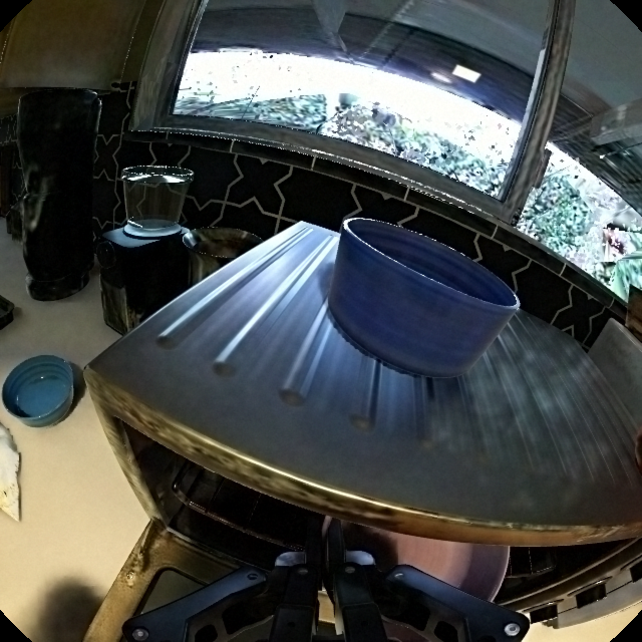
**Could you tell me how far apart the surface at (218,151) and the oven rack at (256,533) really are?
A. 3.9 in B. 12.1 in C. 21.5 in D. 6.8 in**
C

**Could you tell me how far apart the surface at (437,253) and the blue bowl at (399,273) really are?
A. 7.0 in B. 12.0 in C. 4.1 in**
C

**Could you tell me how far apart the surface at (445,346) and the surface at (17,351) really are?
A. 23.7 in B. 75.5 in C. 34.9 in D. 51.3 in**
A

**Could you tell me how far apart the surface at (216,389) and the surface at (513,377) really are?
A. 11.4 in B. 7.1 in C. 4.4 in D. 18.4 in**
B

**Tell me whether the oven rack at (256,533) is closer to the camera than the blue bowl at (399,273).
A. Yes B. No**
B

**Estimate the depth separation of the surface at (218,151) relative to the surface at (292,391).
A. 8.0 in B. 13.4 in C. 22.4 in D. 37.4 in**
B

